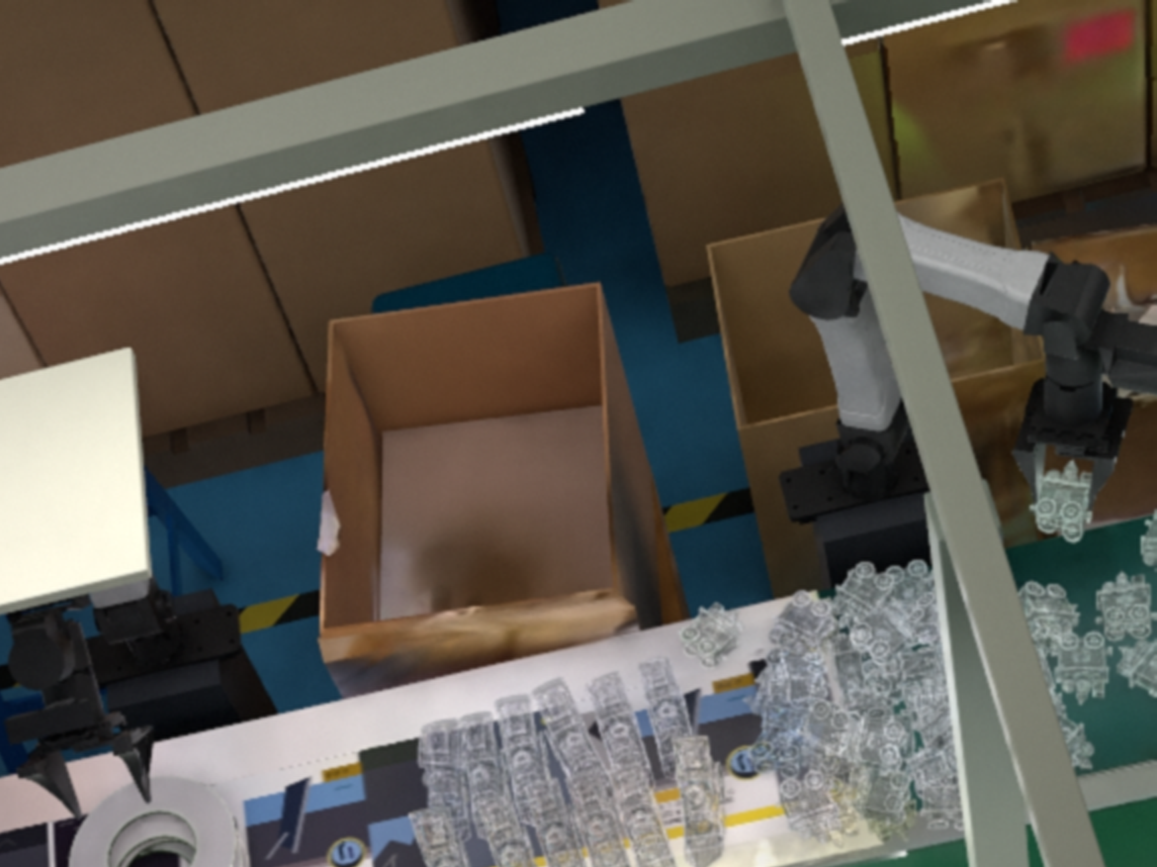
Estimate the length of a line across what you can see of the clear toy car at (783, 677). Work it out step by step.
Real size: about 6.8 cm
Edge pixels: (760, 677), (823, 677)
Apparent size = 823 - 760 = 63 px
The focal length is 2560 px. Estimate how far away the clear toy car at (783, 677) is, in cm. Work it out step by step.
Depth = focal length * real size / apparent size = 2560 * 6.8 / 63 = 276.3 cm
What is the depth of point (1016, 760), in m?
1.504
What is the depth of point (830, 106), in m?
1.817
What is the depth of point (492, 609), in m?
2.872
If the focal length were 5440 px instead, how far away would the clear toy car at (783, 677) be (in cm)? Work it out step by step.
Depth = focal length * real size / apparent size = 5440 * 6.8 / 63 = 587.2 cm
